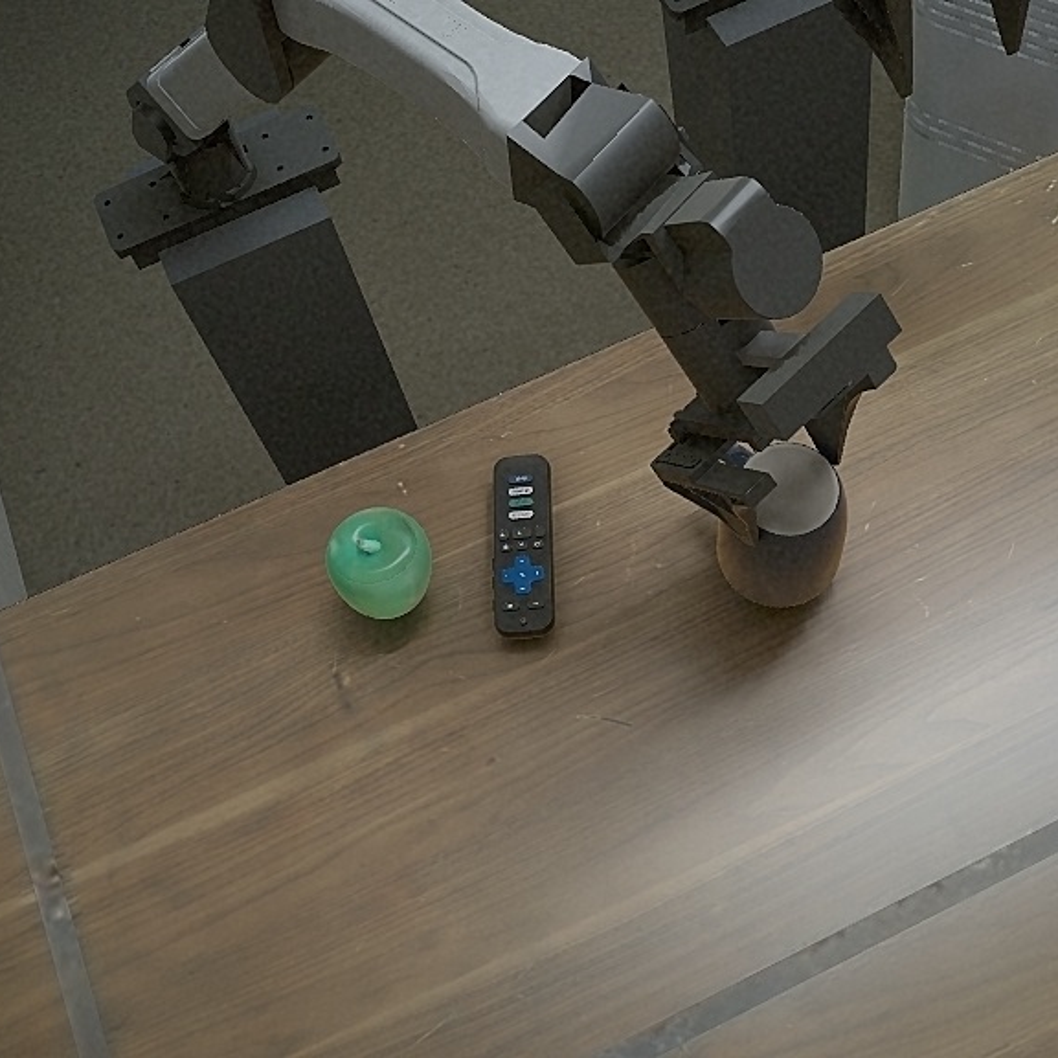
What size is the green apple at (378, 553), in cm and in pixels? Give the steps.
True size ≈ 7.6 cm
Opposite edges: (378, 506), (378, 619)
Apparent size = 619 − 506 = 113 px
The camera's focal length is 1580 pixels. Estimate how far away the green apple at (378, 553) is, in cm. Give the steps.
Distance from the camera = focal length × true size / apparent size = 1580 × 7.6 / 113 = 106.3 cm
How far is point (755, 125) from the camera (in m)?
1.422
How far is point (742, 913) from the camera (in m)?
0.973
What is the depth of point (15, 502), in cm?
225.7
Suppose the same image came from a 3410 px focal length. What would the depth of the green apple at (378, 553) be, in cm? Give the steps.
Distance from the camera = focal length × true size / apparent size = 3410 × 7.6 / 113 = 229.3 cm
